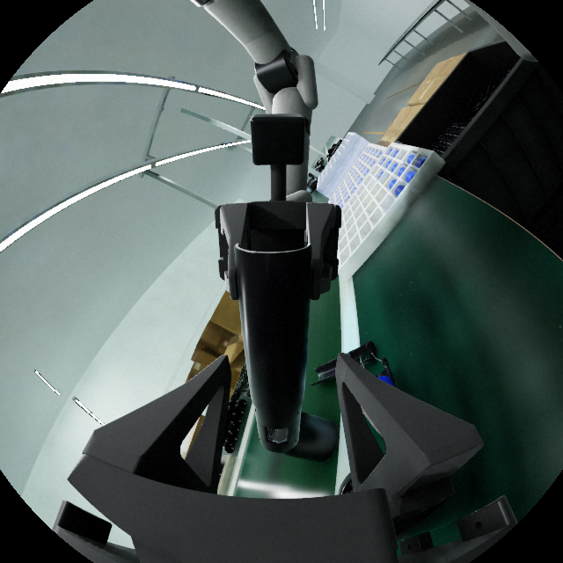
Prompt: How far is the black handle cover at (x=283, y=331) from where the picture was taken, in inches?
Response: About 4.1 inches from the camera.

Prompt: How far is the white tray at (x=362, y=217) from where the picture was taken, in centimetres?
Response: Roughly 56.2 centimetres.

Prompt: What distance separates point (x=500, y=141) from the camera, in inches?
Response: That's 11.2 inches.

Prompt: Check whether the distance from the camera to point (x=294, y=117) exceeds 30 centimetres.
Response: No

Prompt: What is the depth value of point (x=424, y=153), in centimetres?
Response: I'd estimate 36.5 centimetres.

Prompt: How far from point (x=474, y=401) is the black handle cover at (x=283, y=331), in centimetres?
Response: Approximately 20.0 centimetres.

